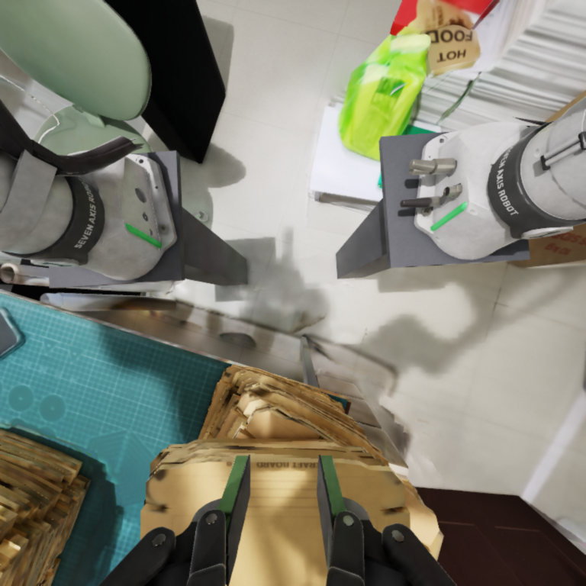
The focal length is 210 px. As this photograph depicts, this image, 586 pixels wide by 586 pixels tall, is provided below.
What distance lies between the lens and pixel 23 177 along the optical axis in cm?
19.3

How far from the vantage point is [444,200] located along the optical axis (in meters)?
0.374

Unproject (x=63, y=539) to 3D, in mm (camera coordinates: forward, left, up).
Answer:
(345, 373, -401)

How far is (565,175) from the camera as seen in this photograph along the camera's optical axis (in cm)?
19.9

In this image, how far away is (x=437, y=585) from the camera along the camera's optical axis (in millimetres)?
70

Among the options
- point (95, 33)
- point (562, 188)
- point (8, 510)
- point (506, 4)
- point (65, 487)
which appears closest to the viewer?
point (562, 188)

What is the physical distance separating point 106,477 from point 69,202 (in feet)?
1.487

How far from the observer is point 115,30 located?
0.432 meters

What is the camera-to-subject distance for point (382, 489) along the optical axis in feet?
0.576

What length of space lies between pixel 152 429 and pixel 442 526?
127.0 centimetres

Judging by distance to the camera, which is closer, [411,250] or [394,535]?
[394,535]

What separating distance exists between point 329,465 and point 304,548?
119 millimetres

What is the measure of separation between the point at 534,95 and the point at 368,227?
0.840 metres

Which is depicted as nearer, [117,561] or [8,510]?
[8,510]

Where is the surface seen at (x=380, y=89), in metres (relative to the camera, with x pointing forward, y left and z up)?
(0.762, -0.313, 0.729)

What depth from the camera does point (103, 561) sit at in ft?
1.210

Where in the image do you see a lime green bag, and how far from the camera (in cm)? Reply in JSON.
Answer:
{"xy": [374, 101], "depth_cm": 78.5}

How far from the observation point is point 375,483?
0.577ft
